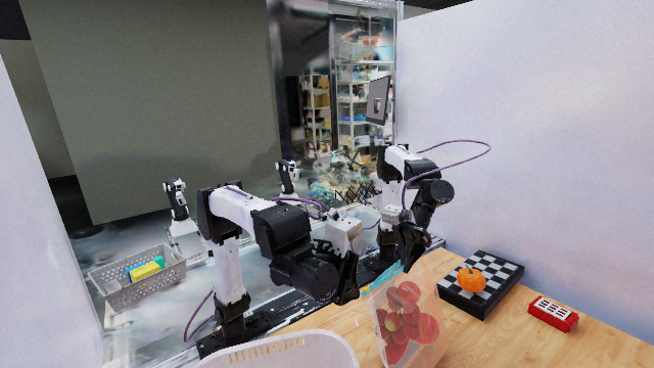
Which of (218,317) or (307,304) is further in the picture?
(307,304)

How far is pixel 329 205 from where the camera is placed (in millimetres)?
1773

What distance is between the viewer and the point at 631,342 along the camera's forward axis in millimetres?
751

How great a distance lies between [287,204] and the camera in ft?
1.658

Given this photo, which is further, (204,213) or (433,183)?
(433,183)

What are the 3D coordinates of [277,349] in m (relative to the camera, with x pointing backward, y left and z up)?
(-0.633, 0.108, -0.361)

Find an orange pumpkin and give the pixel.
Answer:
[476, 284]

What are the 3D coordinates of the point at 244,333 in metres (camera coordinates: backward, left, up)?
(-0.809, 0.230, -0.418)

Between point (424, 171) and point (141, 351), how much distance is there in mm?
906

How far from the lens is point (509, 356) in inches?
28.81

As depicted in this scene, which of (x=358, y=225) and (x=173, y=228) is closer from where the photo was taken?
(x=358, y=225)

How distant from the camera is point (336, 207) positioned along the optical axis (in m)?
1.777

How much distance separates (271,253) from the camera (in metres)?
0.450

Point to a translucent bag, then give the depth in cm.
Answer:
(390, 295), 65.5 cm

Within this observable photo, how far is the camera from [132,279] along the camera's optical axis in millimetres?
1065

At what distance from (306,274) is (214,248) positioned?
0.343 meters

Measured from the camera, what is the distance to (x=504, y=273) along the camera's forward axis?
3.230ft

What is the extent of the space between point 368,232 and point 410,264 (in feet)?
2.176

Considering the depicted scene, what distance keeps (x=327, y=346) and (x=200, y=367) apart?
0.859ft
